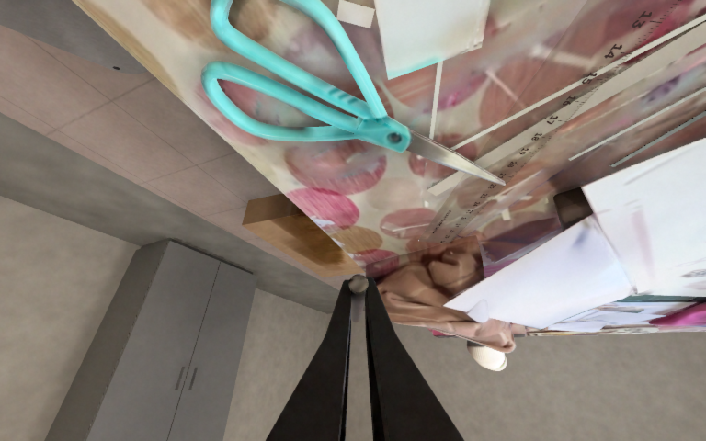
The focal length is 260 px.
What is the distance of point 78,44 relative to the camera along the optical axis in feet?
1.489

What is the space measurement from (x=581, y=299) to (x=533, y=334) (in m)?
0.477

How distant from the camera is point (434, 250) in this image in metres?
0.254

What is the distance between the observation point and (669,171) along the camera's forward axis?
0.117m

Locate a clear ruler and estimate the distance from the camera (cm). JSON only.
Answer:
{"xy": [575, 57], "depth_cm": 10.1}

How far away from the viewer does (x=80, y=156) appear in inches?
50.37

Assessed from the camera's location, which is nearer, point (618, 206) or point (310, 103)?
point (310, 103)

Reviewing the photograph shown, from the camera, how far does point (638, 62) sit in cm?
10.3

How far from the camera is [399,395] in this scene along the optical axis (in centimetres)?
6.8

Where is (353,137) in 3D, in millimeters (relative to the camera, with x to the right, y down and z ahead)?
(0, -40, 128)

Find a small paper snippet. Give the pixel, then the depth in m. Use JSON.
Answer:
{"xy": [353, 9], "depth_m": 0.090}

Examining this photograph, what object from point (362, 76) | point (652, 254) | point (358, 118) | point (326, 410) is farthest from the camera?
point (652, 254)

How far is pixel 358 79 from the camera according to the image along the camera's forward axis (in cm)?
10.3

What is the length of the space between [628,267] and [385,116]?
10.32 inches

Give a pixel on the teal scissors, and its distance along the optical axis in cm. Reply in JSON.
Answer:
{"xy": [370, 130], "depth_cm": 12.4}

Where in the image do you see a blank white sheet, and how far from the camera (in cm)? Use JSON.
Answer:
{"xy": [561, 288], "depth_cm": 24.7}

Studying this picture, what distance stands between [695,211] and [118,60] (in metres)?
0.794

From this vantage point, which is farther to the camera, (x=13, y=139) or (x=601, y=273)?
(x=13, y=139)

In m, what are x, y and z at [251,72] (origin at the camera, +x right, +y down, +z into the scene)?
(-0.042, -0.061, 0.108)

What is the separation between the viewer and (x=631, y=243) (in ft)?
0.603

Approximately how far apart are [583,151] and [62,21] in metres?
0.683
